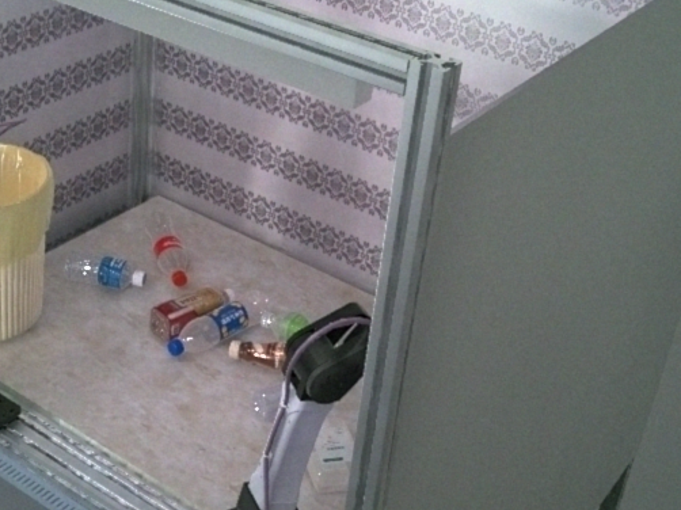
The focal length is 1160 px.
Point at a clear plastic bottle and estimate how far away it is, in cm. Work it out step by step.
Location: (103, 269)
Opposite edges: (65, 263), (135, 277)
Size in pixels = √((135 - 65)² + (277 - 263)²) = 71 px
Real size ≈ 14.4 cm
Depth = focal length · real size / size in pixels = 1160 · 14.4 / 71 = 235.3 cm
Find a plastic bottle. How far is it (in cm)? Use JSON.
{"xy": [200, 337], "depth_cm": 214.9}
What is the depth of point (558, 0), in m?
1.928
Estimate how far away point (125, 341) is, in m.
2.198
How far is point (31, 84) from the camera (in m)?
2.315
